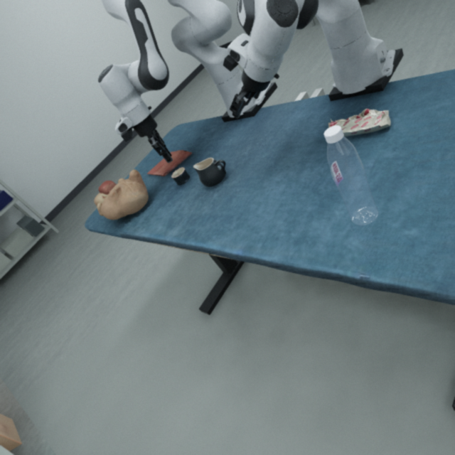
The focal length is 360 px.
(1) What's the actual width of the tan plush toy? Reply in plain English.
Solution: The real width of the tan plush toy is about 0.2 m.
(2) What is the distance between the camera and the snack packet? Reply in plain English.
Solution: The image puts the snack packet at a depth of 0.9 m.
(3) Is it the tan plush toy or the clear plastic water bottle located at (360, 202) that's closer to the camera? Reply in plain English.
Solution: Comparing the tan plush toy with the clear plastic water bottle located at (360, 202), the nearer to the camera is the clear plastic water bottle.
